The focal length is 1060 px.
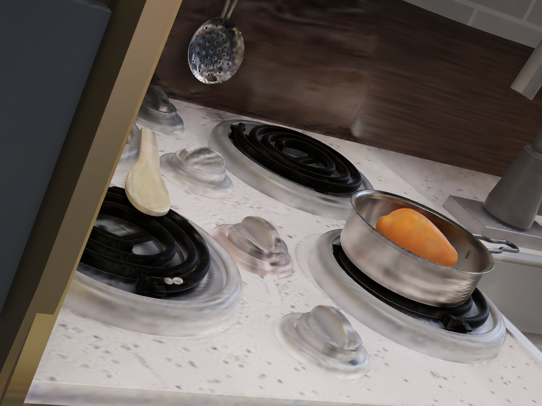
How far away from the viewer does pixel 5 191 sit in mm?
400

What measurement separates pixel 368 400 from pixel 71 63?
0.800 ft

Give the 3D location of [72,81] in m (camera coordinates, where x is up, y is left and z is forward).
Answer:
(0.045, 0.073, 0.389)

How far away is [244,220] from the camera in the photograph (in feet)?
2.088

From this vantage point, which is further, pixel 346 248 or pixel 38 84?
pixel 346 248

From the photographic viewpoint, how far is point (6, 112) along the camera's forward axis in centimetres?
38.4

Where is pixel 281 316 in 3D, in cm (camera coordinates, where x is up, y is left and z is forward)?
(-6.2, -0.6, 57.7)

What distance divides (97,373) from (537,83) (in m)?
0.443

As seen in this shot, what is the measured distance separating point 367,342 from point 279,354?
7.3cm

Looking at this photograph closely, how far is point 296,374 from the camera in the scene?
0.528m

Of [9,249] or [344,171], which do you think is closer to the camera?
[9,249]

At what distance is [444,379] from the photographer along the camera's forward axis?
0.590 m

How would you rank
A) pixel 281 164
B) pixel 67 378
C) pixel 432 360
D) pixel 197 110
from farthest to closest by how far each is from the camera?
pixel 197 110 → pixel 281 164 → pixel 432 360 → pixel 67 378

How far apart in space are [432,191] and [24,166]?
1.833ft

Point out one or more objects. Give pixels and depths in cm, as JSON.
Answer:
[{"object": "metal skimmer", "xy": [229, 57], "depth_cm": 83.2}, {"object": "stove knob", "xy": [346, 343], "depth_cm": 54.5}, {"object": "stainless steel pan", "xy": [410, 280], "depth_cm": 61.2}, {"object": "wooden spoon", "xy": [147, 191], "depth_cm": 60.0}]

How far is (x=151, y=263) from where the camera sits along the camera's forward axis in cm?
53.3

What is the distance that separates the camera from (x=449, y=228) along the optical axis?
0.686m

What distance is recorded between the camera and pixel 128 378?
0.464 meters
